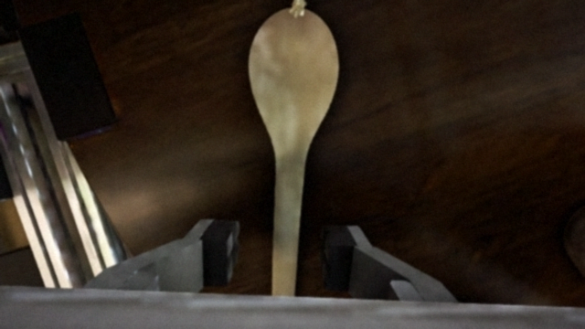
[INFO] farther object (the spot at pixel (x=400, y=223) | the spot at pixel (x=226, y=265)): the spot at pixel (x=400, y=223)
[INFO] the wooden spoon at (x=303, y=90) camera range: 3.8 inches
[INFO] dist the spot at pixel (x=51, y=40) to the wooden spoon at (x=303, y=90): 4.4 inches
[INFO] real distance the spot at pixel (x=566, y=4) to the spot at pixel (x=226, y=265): 7.2 inches
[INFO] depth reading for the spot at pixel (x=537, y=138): 4.0 inches
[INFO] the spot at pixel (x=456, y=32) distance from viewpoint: 3.8 inches
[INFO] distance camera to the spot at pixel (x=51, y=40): 3.7 inches
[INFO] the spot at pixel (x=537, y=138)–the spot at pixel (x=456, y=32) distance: 2.5 inches
